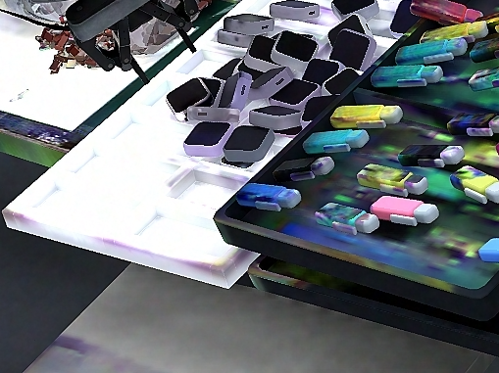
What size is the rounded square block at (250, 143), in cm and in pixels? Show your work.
True size ≈ 5.0 cm
Edge pixels: (226, 142), (271, 144)
Size in the image = √((271 - 226)² + (144 - 142)²) = 45 px
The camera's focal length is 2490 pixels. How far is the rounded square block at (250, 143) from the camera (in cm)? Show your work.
Depth = focal length × true size / size in the image = 2490 × 5.0 / 45 = 276.7 cm
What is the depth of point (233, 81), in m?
2.77
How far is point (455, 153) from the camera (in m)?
2.42
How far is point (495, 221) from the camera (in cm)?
239.5
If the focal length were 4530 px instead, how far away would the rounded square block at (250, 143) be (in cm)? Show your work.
Depth = focal length × true size / size in the image = 4530 × 5.0 / 45 = 503.3 cm
